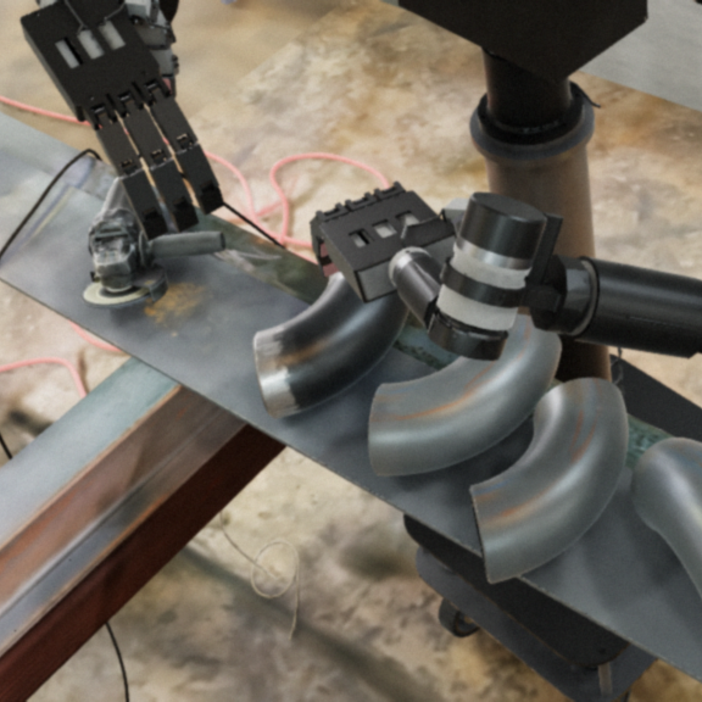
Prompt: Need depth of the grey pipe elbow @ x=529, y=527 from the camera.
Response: Approximately 4.8 ft.

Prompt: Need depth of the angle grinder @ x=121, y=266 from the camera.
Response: Approximately 6.0 ft.

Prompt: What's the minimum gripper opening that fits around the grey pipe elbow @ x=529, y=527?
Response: Approximately 0.4 ft.

